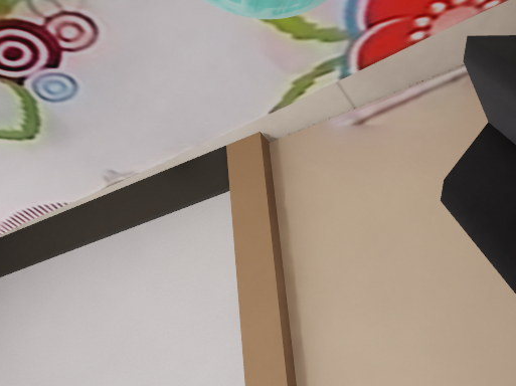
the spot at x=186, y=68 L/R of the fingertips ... right
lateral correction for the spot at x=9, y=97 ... left
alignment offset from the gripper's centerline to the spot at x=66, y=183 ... left: 0.040 meters and down: 0.103 meters
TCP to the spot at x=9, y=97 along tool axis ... 0.182 meters
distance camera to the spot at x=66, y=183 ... 0.340 meters
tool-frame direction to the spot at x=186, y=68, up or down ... down
